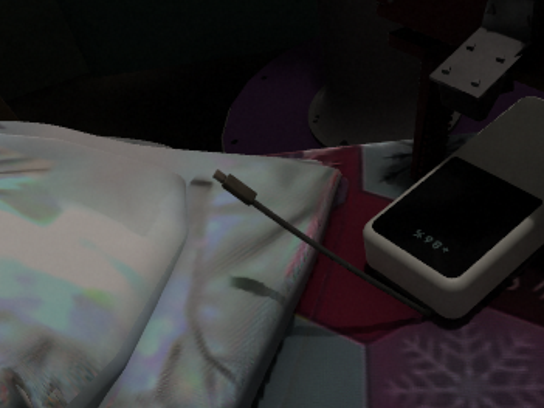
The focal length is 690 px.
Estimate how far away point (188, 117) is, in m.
1.777
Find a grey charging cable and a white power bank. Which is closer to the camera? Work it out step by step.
Grey charging cable: at (245, 197), depth ~ 31.8 cm
White power bank: at (504, 208), depth ~ 35.6 cm
Comparison: 31.8 < 35.6
Answer: grey charging cable
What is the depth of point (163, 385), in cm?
32.2
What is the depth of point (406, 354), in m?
0.352
